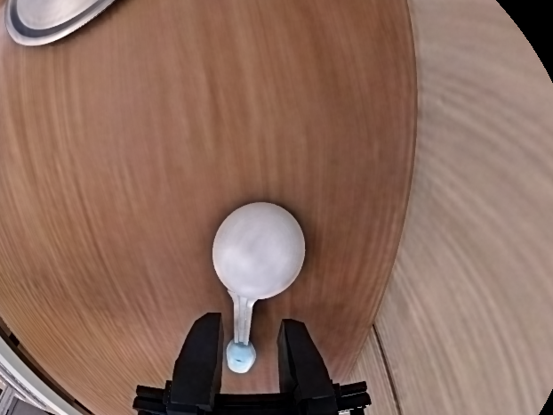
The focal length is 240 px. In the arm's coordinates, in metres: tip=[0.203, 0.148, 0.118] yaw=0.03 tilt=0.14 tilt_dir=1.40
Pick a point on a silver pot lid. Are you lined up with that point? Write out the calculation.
Silver pot lid: pixel (72, 27)
Going straight down, the gripper lands at: (248, 302)
Offset right in the image ≈ -0.077 m
Offset up in the image ≈ 0.148 m
Image right, in the arm's axes = (cos(yaw), sin(yaw)) = (cos(0.03), sin(0.03)) = (1.000, 0.030)
Image up, in the arm's axes = (-sin(yaw), cos(yaw)) = (-0.030, 1.000)
Move = offset right * image right + offset up * image up = -0.077 * (1.000, 0.030) + 0.148 * (-0.030, 1.000) = (-0.081, 0.146) m
Goal = tip + move = (0.203, 0.148) + (-0.081, 0.146) = (0.122, 0.294) m
Length of the move = sqrt((-0.081)^2 + 0.146^2) = 0.167 m
Lined up (within 0.02 m)? 0.167 >= 0.02, so no
